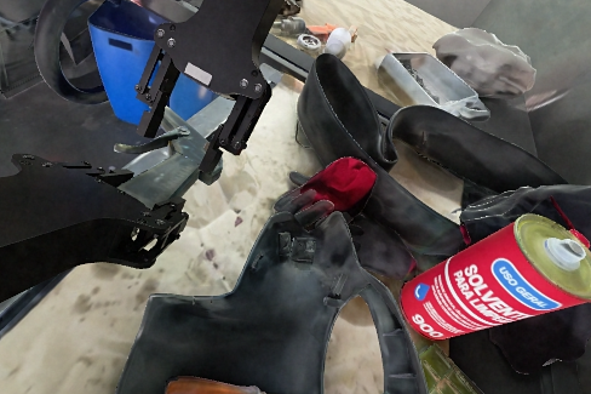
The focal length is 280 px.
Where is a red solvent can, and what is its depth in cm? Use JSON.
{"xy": [439, 307], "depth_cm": 34.0}
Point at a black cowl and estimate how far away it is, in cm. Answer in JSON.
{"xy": [286, 298], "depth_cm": 32.1}
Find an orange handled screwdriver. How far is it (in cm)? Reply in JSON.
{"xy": [176, 392], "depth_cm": 26.1}
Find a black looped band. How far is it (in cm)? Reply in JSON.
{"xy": [330, 118], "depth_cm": 46.7}
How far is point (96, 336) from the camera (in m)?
0.29
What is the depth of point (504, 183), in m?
0.57
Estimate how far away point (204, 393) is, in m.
0.27
